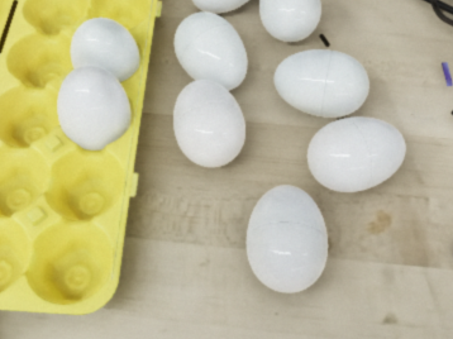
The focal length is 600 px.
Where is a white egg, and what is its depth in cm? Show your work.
Pixel: (80, 95)
Opposite edges: (69, 73), (114, 141)
Size in pixels = √((114 − 69)² + (141 − 73)²) = 82 px
True size ≈ 5.0 cm
Distance = focal length × true size / size in pixels = 600 × 5.0 / 82 = 36.6 cm
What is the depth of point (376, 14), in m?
0.475
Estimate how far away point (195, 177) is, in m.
0.390
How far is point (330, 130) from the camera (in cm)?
36.2
